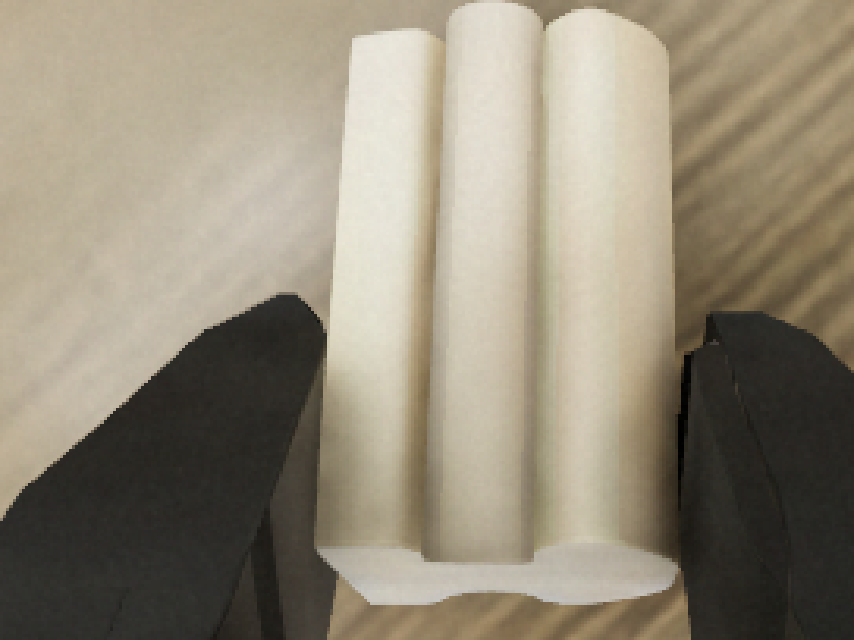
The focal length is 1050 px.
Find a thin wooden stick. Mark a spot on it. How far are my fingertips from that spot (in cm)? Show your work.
Where the fingertips would meet: at (509, 406), depth ≈ 9.8 cm
Thin wooden stick: at (478, 418), depth ≈ 8.1 cm
Forward = object depth - fingertip depth = 8.1 - 9.8 = -1.7 cm
Right of the fingertips ≈ -0.2 cm
Down from the fingertips ≈ -0.3 cm
Total distance = sqrt(forward^2 + right^2 + down^2) = sqrt((-1.7)^2 + (-0.2)^2 + (-0.3)^2) = 1.7 cm
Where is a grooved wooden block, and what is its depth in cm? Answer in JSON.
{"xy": [585, 114], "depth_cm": 9.0}
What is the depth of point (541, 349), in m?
0.087
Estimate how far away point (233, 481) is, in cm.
6.8
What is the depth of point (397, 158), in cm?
9.0
